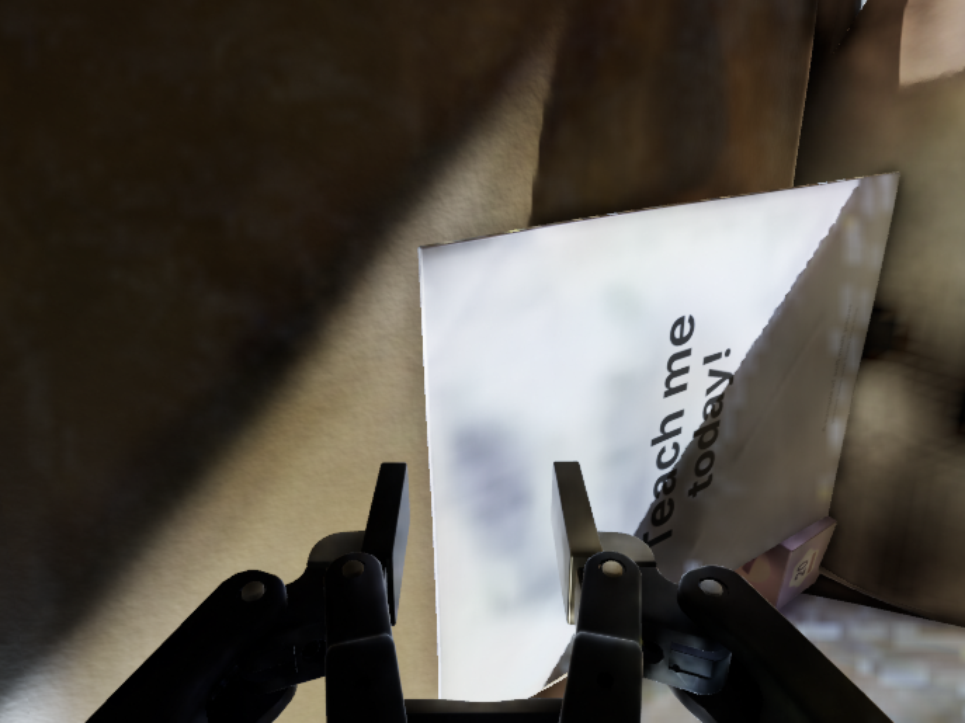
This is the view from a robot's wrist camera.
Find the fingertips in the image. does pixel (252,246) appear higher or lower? Higher.
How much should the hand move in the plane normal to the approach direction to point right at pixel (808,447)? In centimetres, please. Right by 20.9 centimetres / down by 10.4 centimetres.
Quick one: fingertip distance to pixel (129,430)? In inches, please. Around 4.6 inches.
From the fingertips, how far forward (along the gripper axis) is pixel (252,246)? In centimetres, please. Around 5.0 centimetres.
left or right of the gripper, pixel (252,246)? Left.
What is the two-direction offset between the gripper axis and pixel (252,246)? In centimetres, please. Left by 7.4 centimetres / up by 5.8 centimetres.
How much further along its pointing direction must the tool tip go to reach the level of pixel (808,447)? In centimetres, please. Around 19.2 centimetres.
